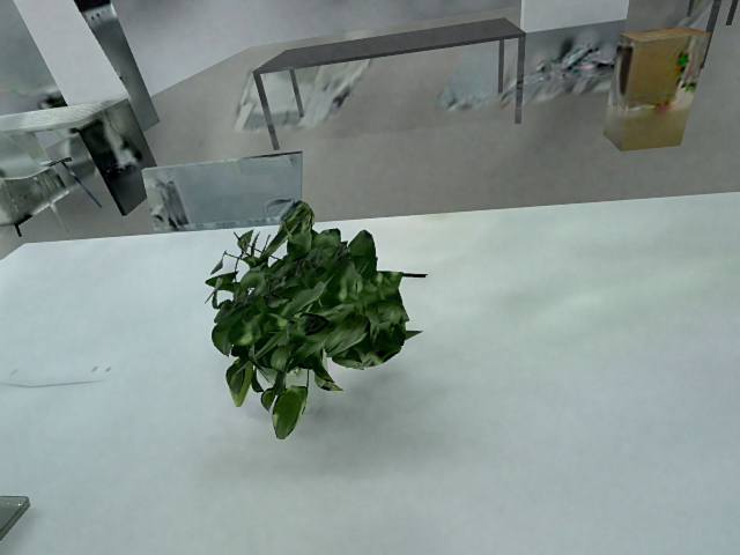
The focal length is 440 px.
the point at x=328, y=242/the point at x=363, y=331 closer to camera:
the point at x=363, y=331
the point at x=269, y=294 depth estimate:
54.7 centimetres
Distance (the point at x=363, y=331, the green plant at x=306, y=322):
7.2 centimetres
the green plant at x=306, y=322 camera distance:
53.6 centimetres
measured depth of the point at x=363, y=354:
58.8 centimetres
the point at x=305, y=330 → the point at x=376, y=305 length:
10.3 centimetres
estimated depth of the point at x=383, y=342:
58.3 centimetres
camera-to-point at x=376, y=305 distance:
58.2 centimetres
